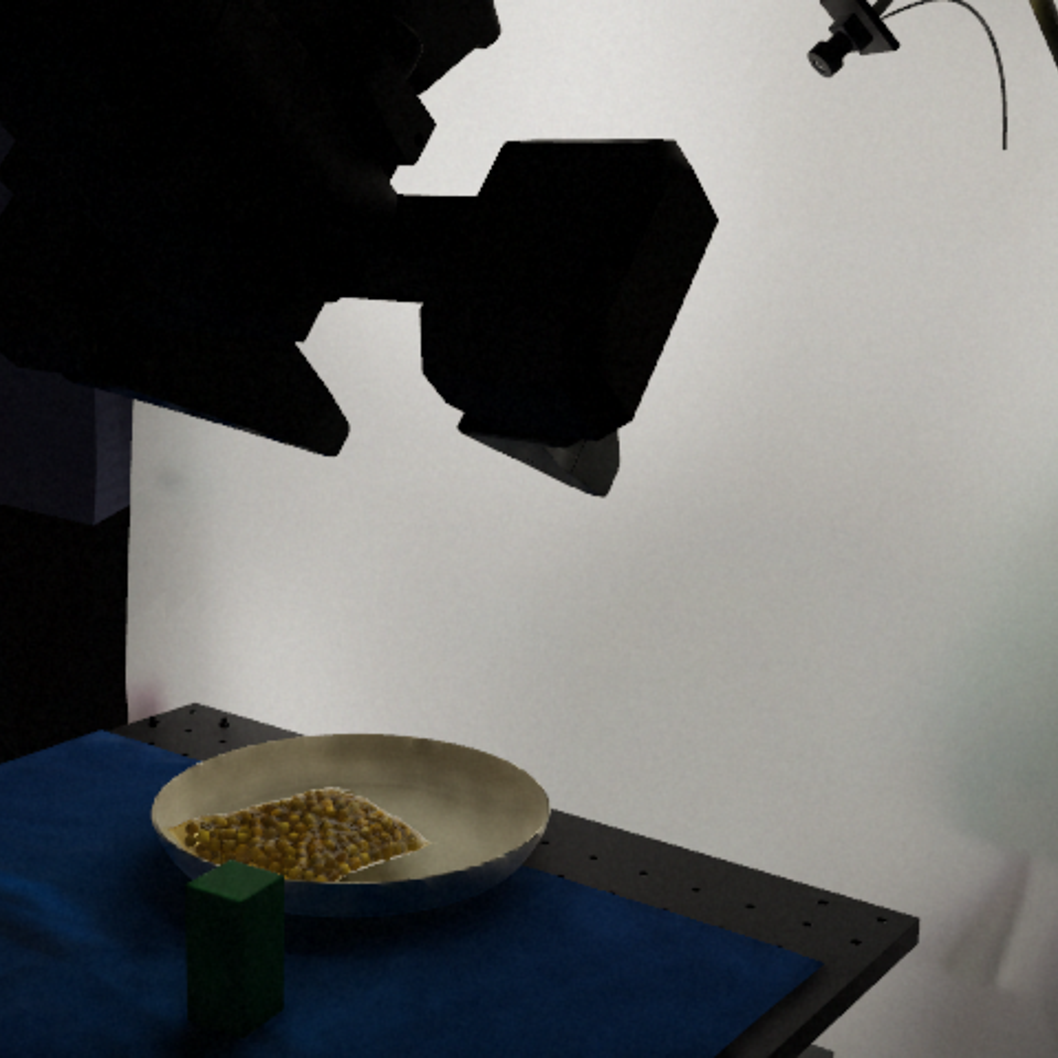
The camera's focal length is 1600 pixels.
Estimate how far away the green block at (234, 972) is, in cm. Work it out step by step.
True size ≈ 6.8 cm
Opposite edges: (234, 859), (234, 1035)
Size in pixels = 1035 - 859 = 176 px
Depth = focal length · true size / size in pixels = 1600 · 6.8 / 176 = 61.8 cm
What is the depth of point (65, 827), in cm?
83.3
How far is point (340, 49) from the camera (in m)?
0.328
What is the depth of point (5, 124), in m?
0.304
